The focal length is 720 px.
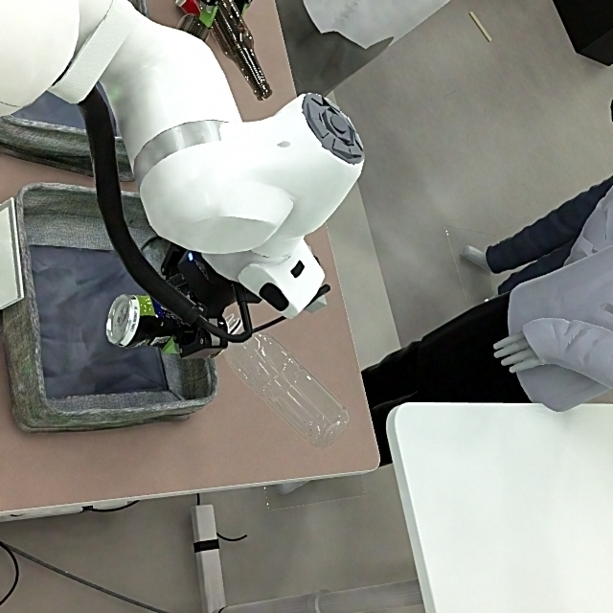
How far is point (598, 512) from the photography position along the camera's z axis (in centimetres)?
147.5

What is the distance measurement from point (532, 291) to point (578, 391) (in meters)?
0.229

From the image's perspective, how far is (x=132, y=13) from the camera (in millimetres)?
506

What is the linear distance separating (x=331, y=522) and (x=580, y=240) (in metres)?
1.091

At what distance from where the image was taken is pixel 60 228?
0.928 meters

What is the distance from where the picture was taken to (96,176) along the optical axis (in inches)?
23.35

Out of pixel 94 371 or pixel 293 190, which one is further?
pixel 94 371

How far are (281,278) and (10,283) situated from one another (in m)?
0.344

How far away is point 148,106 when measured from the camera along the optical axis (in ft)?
1.782

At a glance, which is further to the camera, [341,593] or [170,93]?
[341,593]

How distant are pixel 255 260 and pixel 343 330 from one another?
0.579 m

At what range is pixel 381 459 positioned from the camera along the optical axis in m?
1.865

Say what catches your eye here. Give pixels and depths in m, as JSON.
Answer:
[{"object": "large clear plastic bottle", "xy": [300, 407], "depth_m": 1.001}, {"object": "brown glass bottle", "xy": [244, 58], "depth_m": 1.071}]

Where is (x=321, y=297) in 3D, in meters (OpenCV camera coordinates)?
(0.016, -0.010, 0.761)

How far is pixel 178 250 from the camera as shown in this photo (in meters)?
0.764

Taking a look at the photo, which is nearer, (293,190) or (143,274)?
(293,190)

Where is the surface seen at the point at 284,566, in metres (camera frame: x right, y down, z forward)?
(-0.059, 0.712, 1.975)

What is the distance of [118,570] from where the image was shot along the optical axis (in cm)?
169.0
